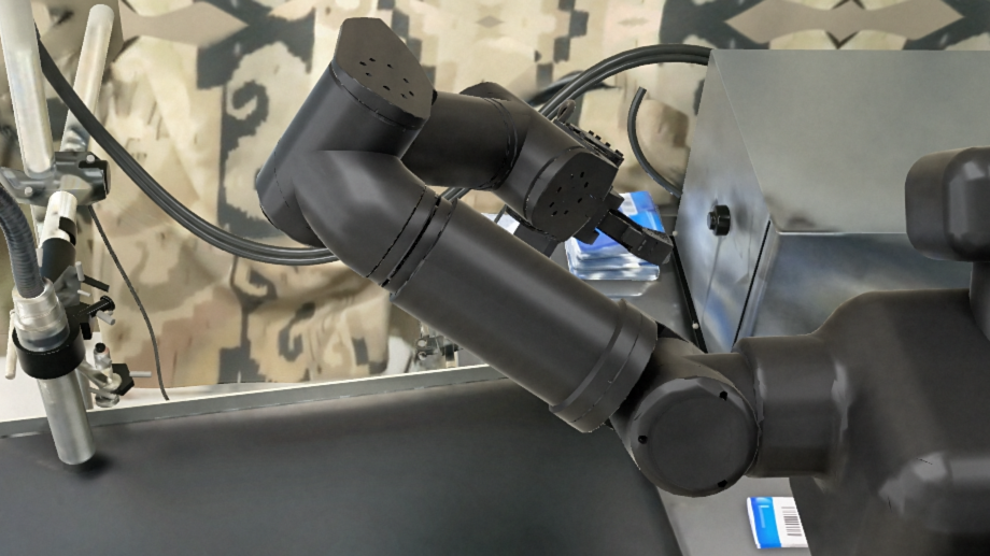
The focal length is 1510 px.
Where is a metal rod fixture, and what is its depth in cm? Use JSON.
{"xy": [111, 379], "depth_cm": 146.0}
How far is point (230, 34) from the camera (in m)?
1.735
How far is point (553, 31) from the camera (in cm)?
175.8
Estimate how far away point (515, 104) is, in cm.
124.7
